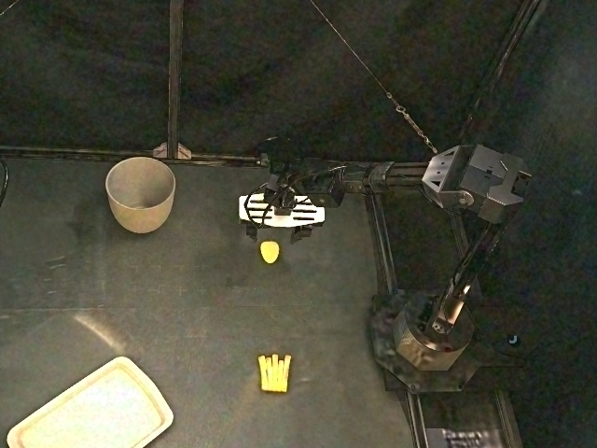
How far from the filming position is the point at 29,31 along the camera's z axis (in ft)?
3.830

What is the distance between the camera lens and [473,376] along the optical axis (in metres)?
1.217

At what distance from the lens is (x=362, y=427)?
116.0cm

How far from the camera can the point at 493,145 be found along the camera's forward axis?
4.367ft

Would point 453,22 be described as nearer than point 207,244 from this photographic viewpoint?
Yes

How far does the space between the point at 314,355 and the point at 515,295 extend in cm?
45.2

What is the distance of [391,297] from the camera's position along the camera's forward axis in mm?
1281

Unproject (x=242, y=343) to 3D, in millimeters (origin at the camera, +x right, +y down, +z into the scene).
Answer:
(-99, 212, 1212)

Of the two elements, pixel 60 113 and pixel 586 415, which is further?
pixel 60 113

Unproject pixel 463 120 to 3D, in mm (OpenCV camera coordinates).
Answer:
(340, -213, 1405)

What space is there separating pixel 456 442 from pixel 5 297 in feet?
2.699

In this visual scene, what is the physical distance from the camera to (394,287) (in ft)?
4.330

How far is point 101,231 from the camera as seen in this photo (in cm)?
129.7

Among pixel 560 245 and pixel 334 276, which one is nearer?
pixel 560 245

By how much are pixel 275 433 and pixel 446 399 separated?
31.7 cm

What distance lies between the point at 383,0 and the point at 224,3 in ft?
0.897

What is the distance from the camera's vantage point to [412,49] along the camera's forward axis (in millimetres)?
1269
